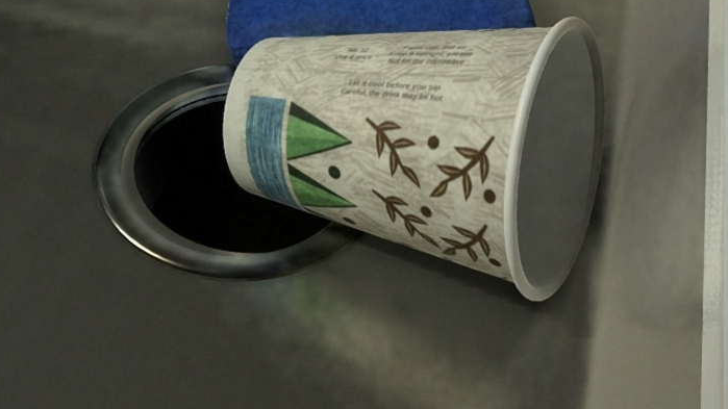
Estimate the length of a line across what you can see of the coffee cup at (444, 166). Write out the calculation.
Physical size ~ 13.0 cm
Endpoints: (235, 181), (601, 155)
Size in pixels = sqrt((601 - 235)**2 + (181 - 155)**2) = 367 px
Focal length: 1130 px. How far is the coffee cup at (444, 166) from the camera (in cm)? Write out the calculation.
Distance from the camera = focal length * physical size / size in pixels = 1130 * 13.0 / 367 = 40.0 cm
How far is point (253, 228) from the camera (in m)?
0.461
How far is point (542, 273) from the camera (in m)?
0.381
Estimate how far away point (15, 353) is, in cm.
37.5
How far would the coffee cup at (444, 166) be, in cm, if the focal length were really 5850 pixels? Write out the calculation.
Distance from the camera = focal length * physical size / size in pixels = 5850 * 13.0 / 367 = 207.2 cm
